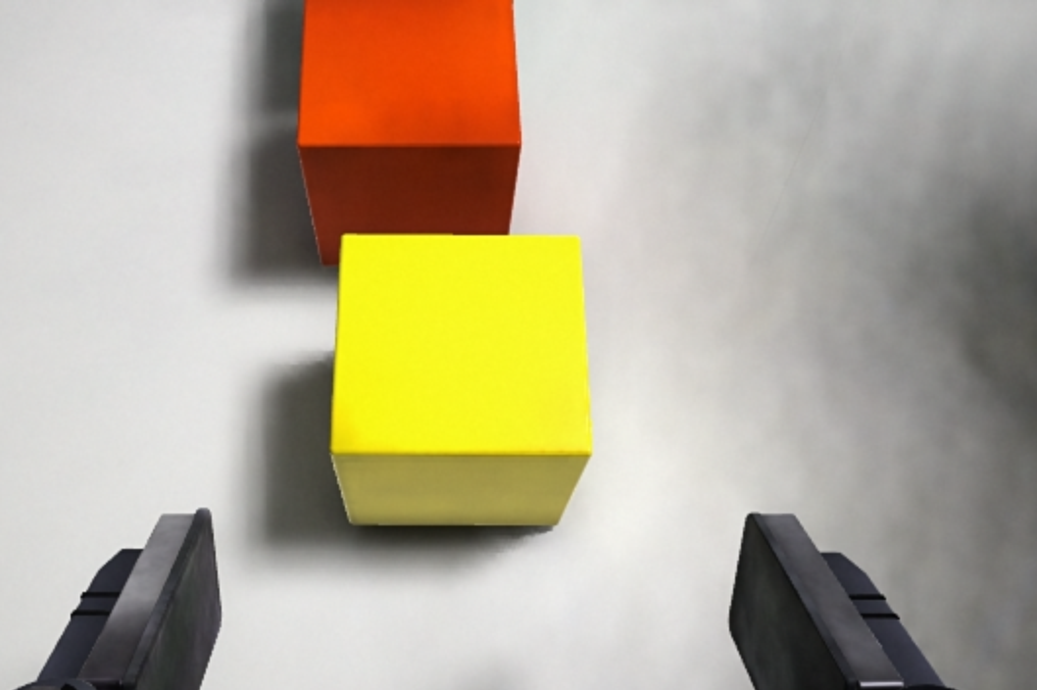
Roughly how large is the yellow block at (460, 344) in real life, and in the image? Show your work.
Real span: about 6.6 cm
Endpoints: (460, 235), (460, 524)
Span in the image = 524 - 235 = 289 px
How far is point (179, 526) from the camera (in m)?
0.126
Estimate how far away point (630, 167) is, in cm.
25.6
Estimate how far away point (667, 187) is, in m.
0.253
